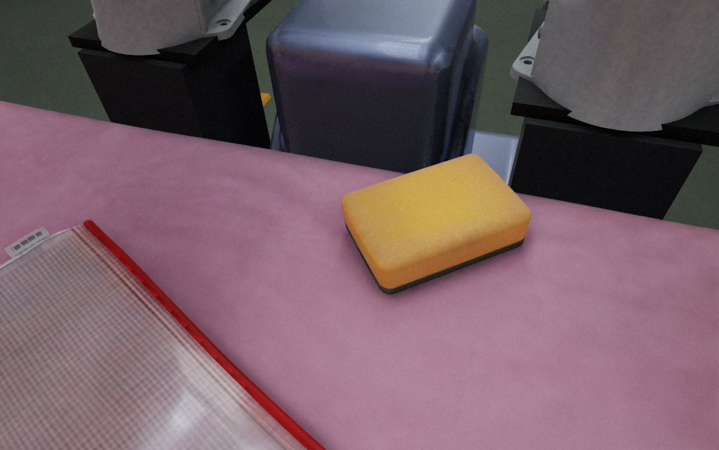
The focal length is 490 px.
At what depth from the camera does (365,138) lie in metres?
0.561

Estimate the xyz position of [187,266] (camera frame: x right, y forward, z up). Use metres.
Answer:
(-0.117, 0.333, -0.028)

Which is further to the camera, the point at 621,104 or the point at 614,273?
the point at 621,104

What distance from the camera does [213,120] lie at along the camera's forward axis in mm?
601

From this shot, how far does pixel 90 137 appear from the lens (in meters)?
0.441

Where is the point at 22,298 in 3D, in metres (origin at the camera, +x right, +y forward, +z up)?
(-0.203, 0.295, -0.044)

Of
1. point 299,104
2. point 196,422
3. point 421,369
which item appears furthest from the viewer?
point 299,104

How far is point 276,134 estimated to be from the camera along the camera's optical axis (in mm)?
639

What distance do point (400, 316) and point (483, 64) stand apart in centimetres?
45.3

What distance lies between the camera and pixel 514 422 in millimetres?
253

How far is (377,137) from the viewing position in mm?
555

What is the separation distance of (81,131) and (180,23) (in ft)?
0.543

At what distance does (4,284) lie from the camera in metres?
0.300

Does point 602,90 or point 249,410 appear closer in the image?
point 249,410

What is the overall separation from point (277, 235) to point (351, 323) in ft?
0.301

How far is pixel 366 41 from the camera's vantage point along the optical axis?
19.39 inches

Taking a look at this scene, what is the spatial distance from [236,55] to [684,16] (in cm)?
47.7
